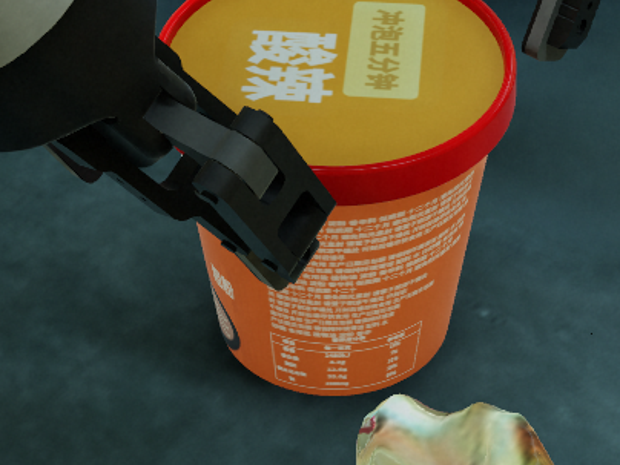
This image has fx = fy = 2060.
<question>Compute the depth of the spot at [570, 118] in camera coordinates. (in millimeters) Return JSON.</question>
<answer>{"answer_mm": 830}</answer>
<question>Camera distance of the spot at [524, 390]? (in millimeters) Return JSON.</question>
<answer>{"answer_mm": 717}</answer>
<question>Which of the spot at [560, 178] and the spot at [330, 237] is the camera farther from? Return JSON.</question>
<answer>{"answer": "spot at [560, 178]"}</answer>
